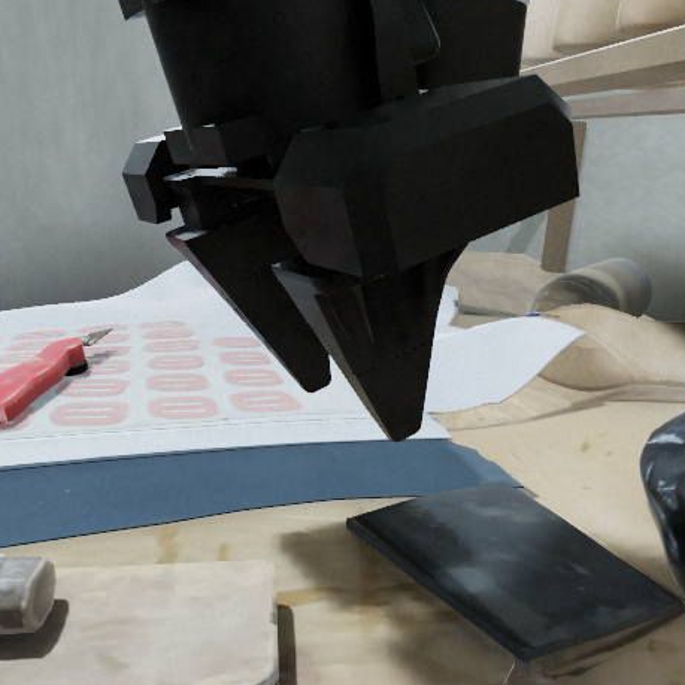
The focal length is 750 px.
What distance is there between the dark blue sheet at <221, 488> and the black square slab at <454, 548> (cm)? A rough figure will do. Return JSON.

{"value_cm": 13}

Check whether the distance from the camera to the red utility knife at <58, 360> is below 30 cm. Return JSON.

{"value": false}

I want the one farther from the camera, the black square slab at <454, 548> or the spot at pixel <367, 45>. Return JSON.

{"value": "black square slab at <454, 548>"}

The white sheet at <327, 430> vs the spot at pixel <60, 599>: how much deeper into the scene is the first (cm)? A rough figure will do. Return JSON.

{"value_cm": 20}

